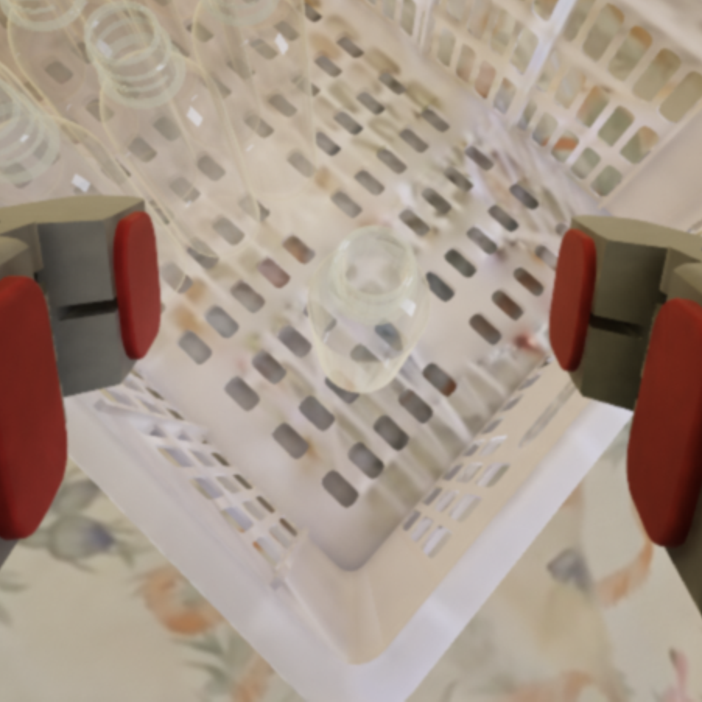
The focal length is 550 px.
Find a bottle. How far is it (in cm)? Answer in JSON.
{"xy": [179, 139], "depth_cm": 23.4}
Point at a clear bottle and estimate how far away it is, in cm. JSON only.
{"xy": [358, 312], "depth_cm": 20.5}
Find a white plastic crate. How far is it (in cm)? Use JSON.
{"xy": [321, 634], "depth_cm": 18.1}
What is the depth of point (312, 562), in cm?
27.1
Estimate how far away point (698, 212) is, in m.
0.299
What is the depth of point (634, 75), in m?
0.292
